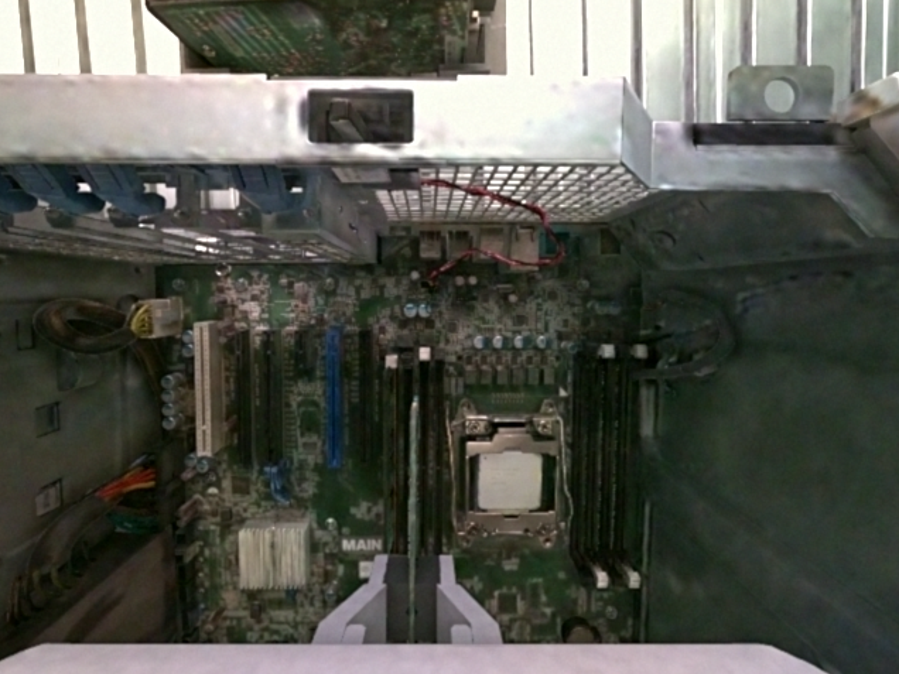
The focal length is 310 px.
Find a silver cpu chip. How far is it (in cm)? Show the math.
Pixel: (498, 492)
Edge pixels: (508, 447), (508, 515)
Apparent size = 515 - 447 = 68 px
Physical size ≈ 4.7 cm
Distance = focal length · physical size / apparent size = 310 · 4.7 / 68 = 21.4 cm
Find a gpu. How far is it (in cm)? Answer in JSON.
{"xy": [410, 20], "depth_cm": 15.4}
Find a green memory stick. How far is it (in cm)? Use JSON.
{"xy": [413, 423], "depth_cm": 11.4}
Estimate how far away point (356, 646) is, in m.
0.077
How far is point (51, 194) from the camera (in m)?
0.089
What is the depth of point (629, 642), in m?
0.221
